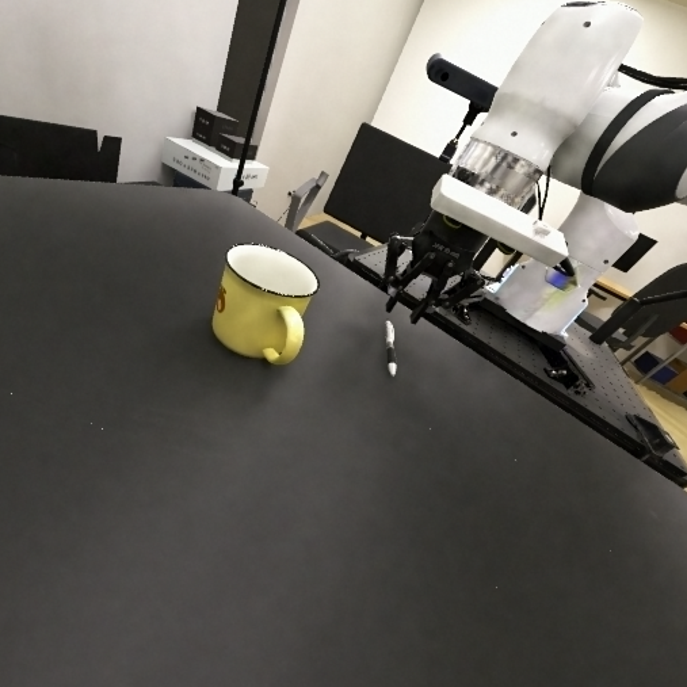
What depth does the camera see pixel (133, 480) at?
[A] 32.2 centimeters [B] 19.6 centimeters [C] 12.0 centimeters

B

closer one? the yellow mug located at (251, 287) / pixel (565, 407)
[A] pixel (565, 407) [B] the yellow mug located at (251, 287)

B

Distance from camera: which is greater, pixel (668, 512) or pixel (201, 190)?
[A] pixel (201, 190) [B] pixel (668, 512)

A

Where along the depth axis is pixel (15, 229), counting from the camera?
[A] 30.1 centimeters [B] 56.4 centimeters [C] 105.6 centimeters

A

